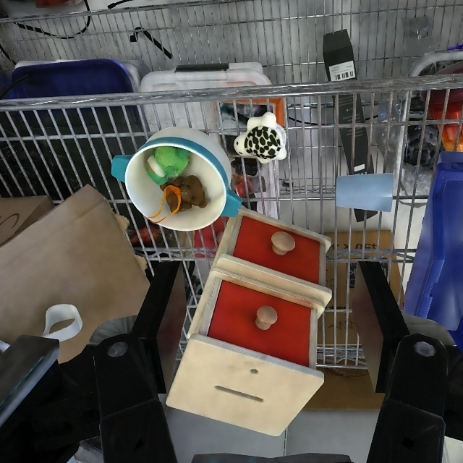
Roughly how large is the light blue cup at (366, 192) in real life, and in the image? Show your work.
Actual size ≈ 6.7 cm
Opposite edges: (335, 192), (392, 192)
Apparent size = 392 - 335 = 57 px
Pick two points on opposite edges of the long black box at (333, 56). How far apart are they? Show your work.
Actual size ≈ 6.4 cm
Opposite edges: (323, 58), (353, 53)
Apparent size = √((353 - 323)² + (58 - 53)²) = 30 px
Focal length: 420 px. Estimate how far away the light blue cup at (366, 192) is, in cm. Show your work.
Distance from the camera = focal length × actual size / apparent size = 420 × 6.7 / 57 = 49.4 cm
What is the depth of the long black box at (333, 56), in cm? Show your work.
Distance from the camera = focal length × actual size / apparent size = 420 × 6.4 / 30 = 89.6 cm
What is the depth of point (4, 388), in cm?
8.6
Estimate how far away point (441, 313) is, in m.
0.671
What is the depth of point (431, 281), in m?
0.453
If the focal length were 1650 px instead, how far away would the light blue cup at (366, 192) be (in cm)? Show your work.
Distance from the camera = focal length × actual size / apparent size = 1650 × 6.7 / 57 = 193.9 cm
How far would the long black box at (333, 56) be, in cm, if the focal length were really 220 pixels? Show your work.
Distance from the camera = focal length × actual size / apparent size = 220 × 6.4 / 30 = 46.9 cm
